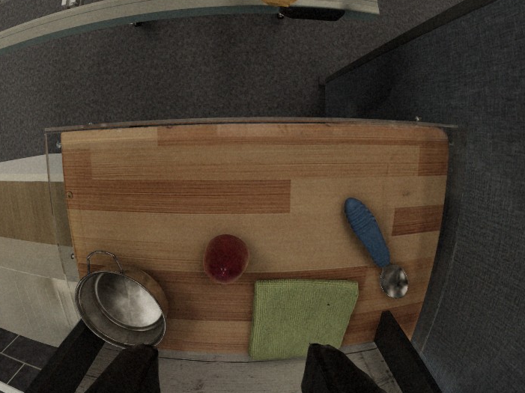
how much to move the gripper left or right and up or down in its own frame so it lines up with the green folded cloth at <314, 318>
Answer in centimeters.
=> Right by 8.6 cm, down by 9.2 cm.
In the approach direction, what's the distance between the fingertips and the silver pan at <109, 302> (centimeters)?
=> 18.6 cm.
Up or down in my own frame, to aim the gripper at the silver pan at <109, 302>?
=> Down.
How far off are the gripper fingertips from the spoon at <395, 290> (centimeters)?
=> 25.5 cm.
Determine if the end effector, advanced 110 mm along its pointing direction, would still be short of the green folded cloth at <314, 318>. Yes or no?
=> Yes.
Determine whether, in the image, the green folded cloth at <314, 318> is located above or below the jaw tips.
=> Above.
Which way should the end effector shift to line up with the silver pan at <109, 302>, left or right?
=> Left.
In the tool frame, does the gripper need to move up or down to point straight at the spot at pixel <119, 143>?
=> Up.
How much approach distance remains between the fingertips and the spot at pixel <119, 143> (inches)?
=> 6.7 in.
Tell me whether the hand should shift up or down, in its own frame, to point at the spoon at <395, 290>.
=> Down.
